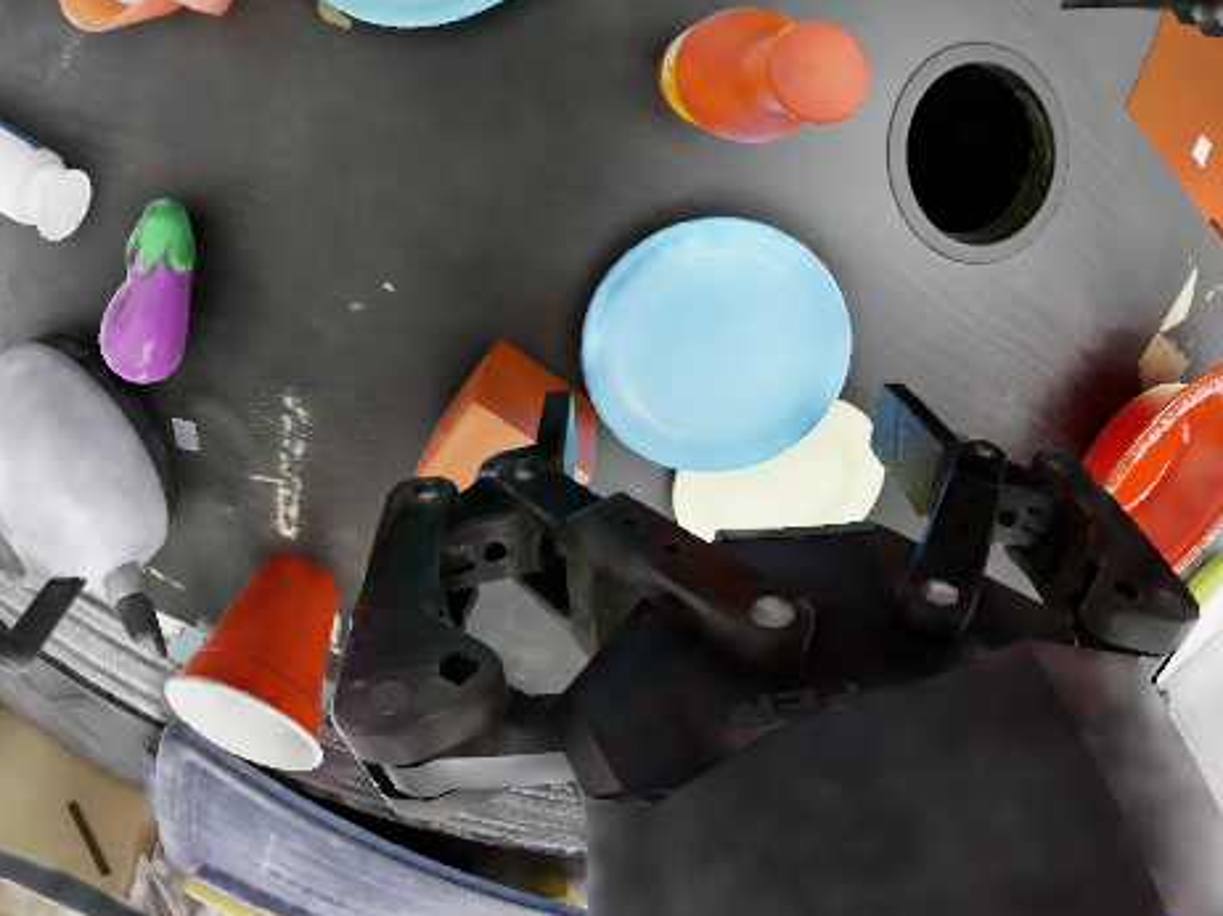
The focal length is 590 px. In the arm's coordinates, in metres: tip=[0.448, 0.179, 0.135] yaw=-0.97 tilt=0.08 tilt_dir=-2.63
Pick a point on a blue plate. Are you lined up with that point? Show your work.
Blue plate: at (763, 321)
Spot straight below the gripper: (701, 333)
Offset right in the image ≈ 0.024 m
Offset up in the image ≈ 0.004 m
Image right, in the arm's axes = (cos(yaw), sin(yaw)) = (cos(-0.97), sin(-0.97)) = (0.565, -0.825)
Image up, in the arm's axes = (-sin(yaw), cos(yaw)) = (0.825, 0.565)
Move = offset right * image right + offset up * image up = 0.024 * (0.565, -0.825) + 0.004 * (0.825, 0.565) = (0.017, -0.018) m
New position = tip + move = (0.448, 0.179) + (0.017, -0.018) = (0.465, 0.161) m
Length of the move = sqrt(0.017^2 + (-0.018)^2) = 0.025 m
Lined up (within 0.02 m)? 0.025 >= 0.02, so no
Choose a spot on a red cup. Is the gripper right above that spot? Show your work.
Red cup: at (284, 639)
Spot straight below the gripper: (701, 333)
Offset right in the image ≈ -0.187 m
Offset up in the image ≈ -0.119 m
Image right, in the arm's axes = (cos(yaw), sin(yaw)) = (cos(-0.97), sin(-0.97)) = (0.565, -0.825)
Image up, in the arm's axes = (-sin(yaw), cos(yaw)) = (0.825, 0.565)
Move = offset right * image right + offset up * image up = -0.187 * (0.565, -0.825) + (-0.119) * (0.825, 0.565) = (-0.204, 0.087) m
New position = tip + move = (0.448, 0.179) + (-0.204, 0.087) = (0.244, 0.266) m
Length of the move = sqrt((-0.204)^2 + 0.087^2) = 0.222 m
Lined up (within 0.02 m)? 0.222 >= 0.02, so no
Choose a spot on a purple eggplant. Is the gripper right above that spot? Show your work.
Purple eggplant: at (152, 287)
Spot straight below the gripper: (701, 333)
Offset right in the image ≈ -0.203 m
Offset up in the image ≈ 0.041 m
Image right, in the arm's axes = (cos(yaw), sin(yaw)) = (cos(-0.97), sin(-0.97)) = (0.565, -0.825)
Image up, in the arm's axes = (-sin(yaw), cos(yaw)) = (0.825, 0.565)
Move = offset right * image right + offset up * image up = -0.203 * (0.565, -0.825) + 0.041 * (0.825, 0.565) = (-0.081, 0.191) m
New position = tip + move = (0.448, 0.179) + (-0.081, 0.191) = (0.367, 0.370) m
Length of the move = sqrt((-0.081)^2 + 0.191^2) = 0.207 m
Lined up (within 0.02 m)? 0.207 >= 0.02, so no
